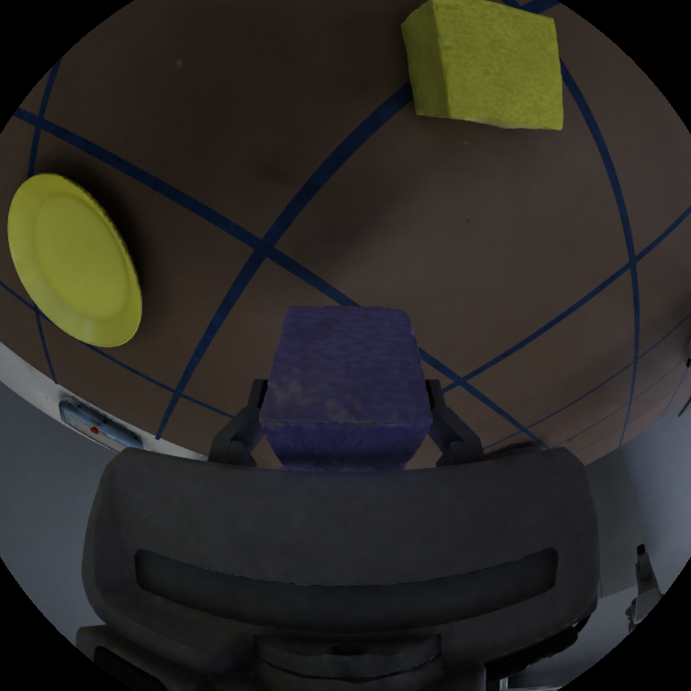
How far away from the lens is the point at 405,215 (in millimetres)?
161

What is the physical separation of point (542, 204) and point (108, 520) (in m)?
0.29

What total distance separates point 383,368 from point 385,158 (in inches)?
4.76

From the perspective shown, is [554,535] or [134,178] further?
[134,178]

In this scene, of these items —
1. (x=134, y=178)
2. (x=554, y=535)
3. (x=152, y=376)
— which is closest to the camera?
(x=554, y=535)

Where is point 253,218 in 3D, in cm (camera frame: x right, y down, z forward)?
(-5.9, -8.2, 16.0)

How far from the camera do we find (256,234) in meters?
0.17

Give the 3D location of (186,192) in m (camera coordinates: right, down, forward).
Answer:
(-0.103, -0.099, 0.142)

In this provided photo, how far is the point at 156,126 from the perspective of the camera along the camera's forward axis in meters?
0.10

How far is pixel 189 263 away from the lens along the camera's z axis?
7.13 inches

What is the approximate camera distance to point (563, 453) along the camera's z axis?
83mm

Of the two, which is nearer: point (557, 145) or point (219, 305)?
point (557, 145)

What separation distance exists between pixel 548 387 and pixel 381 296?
11.56 inches

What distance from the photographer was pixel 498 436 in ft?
1.40

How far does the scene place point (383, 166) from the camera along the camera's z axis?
0.14 metres

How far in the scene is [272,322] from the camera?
0.747ft

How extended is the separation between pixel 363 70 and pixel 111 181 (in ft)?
0.59
